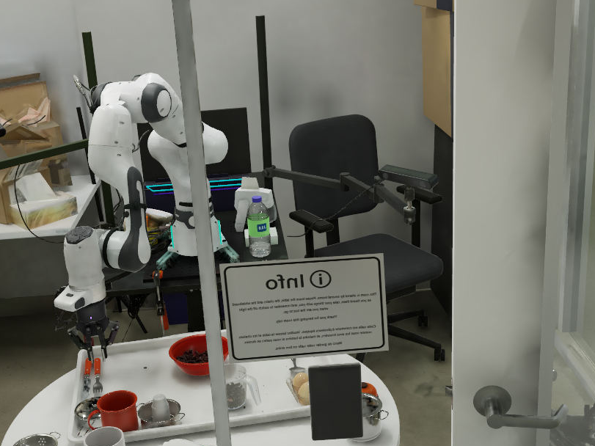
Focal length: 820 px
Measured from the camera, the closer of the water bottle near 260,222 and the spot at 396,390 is the water bottle near 260,222.
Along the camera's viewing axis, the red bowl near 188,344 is 2.17m out.
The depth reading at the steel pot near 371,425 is 1.79m.
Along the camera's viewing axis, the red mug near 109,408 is 1.88m out.
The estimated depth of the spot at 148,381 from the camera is 2.08m.
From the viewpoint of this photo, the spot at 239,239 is 2.69m away.
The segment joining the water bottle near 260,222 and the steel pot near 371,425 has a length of 0.88m.
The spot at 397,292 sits 3.32m from the camera.
